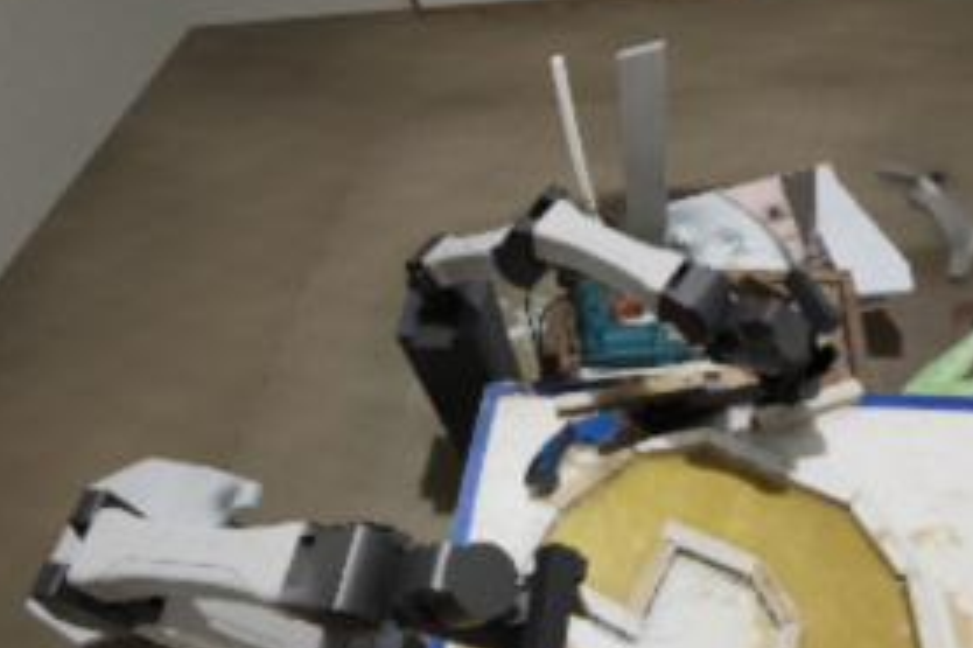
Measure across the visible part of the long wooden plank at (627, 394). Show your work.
Real span ≈ 22.7 cm
Edges: (557, 407), (705, 381)
Apparent span = √((705 − 557)² + (407 − 381)²) = 150 px
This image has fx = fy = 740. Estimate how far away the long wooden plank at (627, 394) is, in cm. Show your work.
Distance from the camera = focal length × real span ÷ apparent span = 740 × 22.7 ÷ 150 = 112.0 cm
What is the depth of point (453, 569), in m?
0.534
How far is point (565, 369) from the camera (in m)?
1.266
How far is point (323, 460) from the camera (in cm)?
195.4
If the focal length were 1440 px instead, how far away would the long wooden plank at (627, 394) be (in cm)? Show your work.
Distance from the camera = focal length × real span ÷ apparent span = 1440 × 22.7 ÷ 150 = 217.9 cm
